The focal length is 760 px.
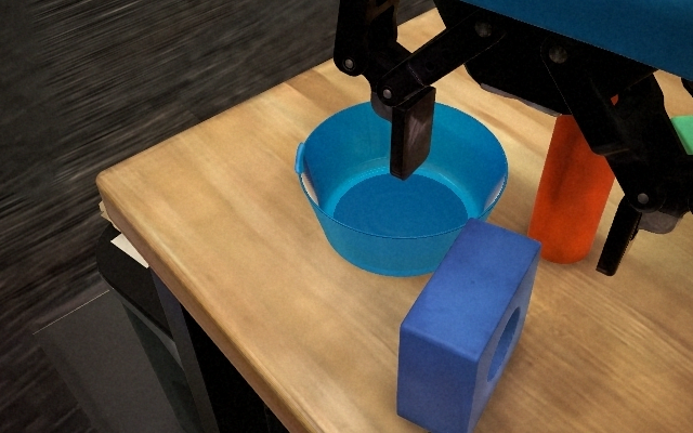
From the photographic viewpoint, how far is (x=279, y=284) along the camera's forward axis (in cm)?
43.8

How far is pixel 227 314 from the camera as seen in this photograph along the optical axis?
0.424 metres

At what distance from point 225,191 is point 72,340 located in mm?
1251

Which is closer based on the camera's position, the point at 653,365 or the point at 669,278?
the point at 653,365

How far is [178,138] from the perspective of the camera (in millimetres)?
531

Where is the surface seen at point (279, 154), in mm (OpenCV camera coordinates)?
(-45, -42, 516)

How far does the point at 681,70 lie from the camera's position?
0.424ft

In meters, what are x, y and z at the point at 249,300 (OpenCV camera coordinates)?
(-0.055, 0.048, 0.430)

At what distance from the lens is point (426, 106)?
1.008 ft

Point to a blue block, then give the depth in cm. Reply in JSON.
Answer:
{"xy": [474, 342], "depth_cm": 31.4}

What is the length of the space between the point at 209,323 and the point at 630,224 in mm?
256

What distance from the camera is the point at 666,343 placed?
1.320 feet

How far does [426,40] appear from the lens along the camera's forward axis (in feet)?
1.986

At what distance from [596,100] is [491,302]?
0.395 ft

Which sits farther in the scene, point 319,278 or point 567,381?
point 319,278

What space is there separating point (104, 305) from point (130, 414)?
0.937 feet

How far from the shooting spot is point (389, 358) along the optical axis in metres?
0.401

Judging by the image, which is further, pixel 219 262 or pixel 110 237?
pixel 110 237
